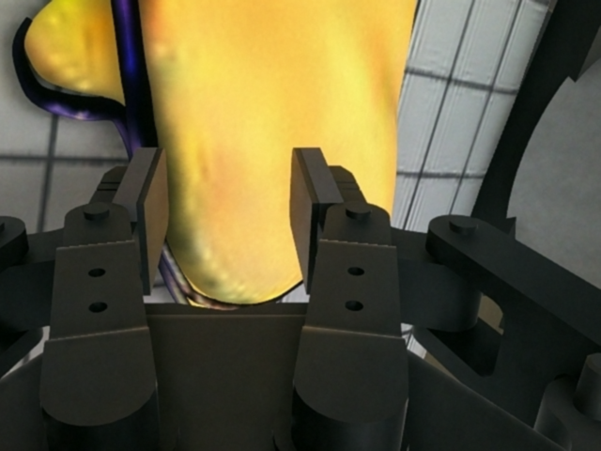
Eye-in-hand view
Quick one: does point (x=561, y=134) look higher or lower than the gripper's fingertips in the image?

Higher

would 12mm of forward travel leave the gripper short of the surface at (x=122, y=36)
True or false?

True

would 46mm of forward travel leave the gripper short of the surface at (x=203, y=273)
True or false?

False

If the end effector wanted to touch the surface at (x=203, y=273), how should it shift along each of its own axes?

Left: 9mm, down: 41mm and forward: 28mm

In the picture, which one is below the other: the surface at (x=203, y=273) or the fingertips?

The surface at (x=203, y=273)

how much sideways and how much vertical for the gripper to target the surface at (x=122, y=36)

Left: 28mm and up: 34mm

